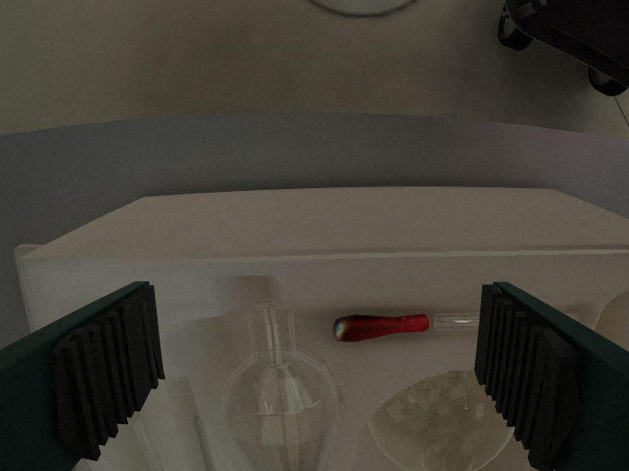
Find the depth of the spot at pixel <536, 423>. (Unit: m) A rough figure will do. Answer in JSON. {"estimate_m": 0.07}
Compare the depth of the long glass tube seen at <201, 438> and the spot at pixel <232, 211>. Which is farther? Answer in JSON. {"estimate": "spot at pixel <232, 211>"}
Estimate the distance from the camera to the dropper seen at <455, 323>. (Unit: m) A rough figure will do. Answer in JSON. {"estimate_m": 0.18}
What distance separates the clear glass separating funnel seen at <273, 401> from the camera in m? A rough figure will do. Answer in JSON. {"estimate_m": 0.17}
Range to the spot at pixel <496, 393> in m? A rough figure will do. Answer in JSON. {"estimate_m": 0.09}
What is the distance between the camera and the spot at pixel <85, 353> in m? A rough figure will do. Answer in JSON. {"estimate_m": 0.07}
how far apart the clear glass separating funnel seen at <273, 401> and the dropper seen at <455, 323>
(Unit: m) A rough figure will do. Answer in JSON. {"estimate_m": 0.08}
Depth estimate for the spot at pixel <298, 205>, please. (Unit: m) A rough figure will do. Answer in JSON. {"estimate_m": 0.26}
